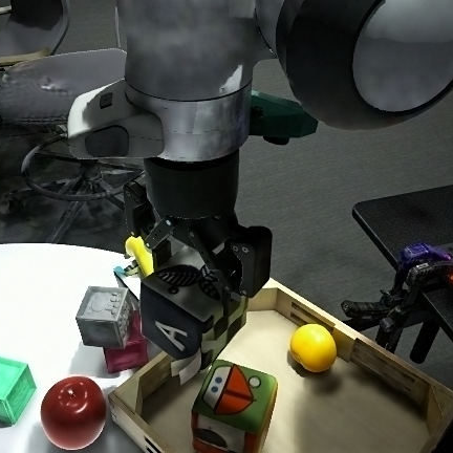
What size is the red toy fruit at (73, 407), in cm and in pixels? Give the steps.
Real span ≈ 7.8 cm
Opposite edges: (73, 376), (73, 449)
Span in the image = 449 - 376 = 73 px
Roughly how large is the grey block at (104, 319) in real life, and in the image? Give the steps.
Real span ≈ 7.6 cm
Opposite edges: (103, 347), (106, 286)
Span in the image = √((106 - 103)² + (347 - 286)²) = 61 px
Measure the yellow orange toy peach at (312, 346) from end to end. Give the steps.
Real span ≈ 6.0 cm
Opposite edges: (302, 326), (324, 370)
Span in the image = √((324 - 302)² + (370 - 326)²) = 49 px
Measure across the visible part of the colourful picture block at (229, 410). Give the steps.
Real span ≈ 8.4 cm
Opposite edges: (194, 401), (270, 421)
Span in the image = √((270 - 194)² + (421 - 401)²) = 79 px
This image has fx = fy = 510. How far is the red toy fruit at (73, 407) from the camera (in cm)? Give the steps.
Distance = focal length × real span / span in the image = 510 × 7.8 / 73 = 54.5 cm
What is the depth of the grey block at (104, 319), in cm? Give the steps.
Distance = focal length × real span / span in the image = 510 × 7.6 / 61 = 63.5 cm
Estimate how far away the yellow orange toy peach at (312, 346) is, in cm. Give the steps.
Distance = focal length × real span / span in the image = 510 × 6.0 / 49 = 62.4 cm
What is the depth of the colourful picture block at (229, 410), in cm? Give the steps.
Distance = focal length × real span / span in the image = 510 × 8.4 / 79 = 54.2 cm
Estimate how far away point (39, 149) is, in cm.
206.8
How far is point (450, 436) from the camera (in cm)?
86.3
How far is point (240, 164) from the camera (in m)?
2.433
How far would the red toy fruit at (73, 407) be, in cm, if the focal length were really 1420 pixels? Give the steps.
Distance = focal length × real span / span in the image = 1420 × 7.8 / 73 = 151.7 cm
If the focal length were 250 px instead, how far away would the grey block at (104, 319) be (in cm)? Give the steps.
Distance = focal length × real span / span in the image = 250 × 7.6 / 61 = 31.1 cm
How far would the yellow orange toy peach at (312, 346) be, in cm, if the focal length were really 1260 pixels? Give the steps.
Distance = focal length × real span / span in the image = 1260 × 6.0 / 49 = 154.3 cm
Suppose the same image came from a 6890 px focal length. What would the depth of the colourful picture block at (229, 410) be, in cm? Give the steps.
Distance = focal length × real span / span in the image = 6890 × 8.4 / 79 = 732.6 cm
